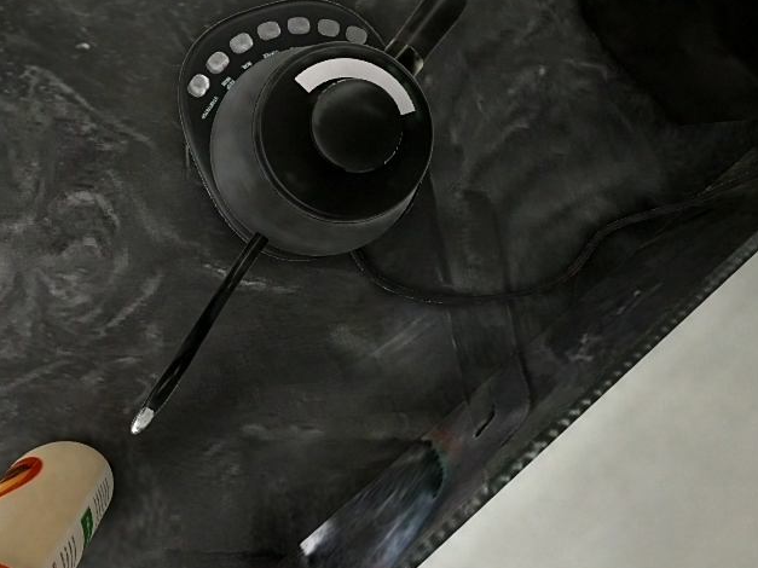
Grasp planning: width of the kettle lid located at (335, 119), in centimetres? about 7.7 centimetres
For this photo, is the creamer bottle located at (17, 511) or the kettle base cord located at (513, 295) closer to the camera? the creamer bottle
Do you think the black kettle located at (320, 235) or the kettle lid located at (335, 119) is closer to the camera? the kettle lid
